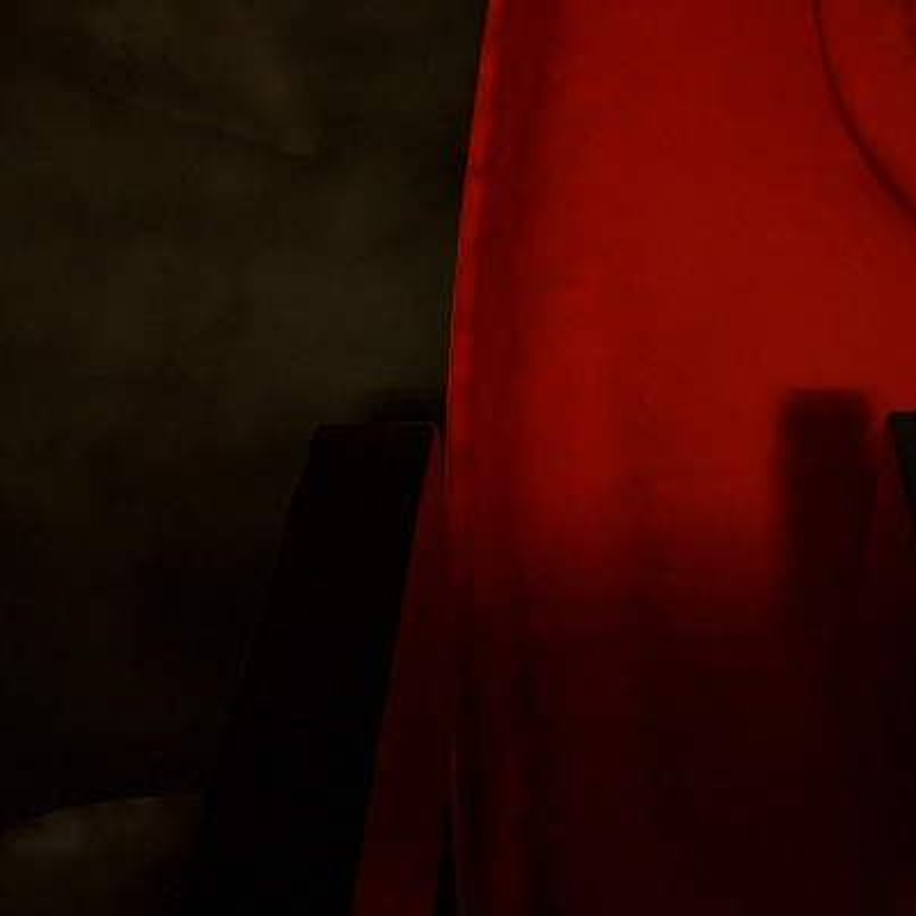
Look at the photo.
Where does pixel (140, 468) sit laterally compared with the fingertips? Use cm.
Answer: Probably 4.2 centimeters left.
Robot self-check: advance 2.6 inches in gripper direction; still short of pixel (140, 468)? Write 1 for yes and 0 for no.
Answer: 0
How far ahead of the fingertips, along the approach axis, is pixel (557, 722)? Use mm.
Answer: Approx. 7 millimeters.
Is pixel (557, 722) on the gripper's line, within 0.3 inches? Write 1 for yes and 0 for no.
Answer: 0
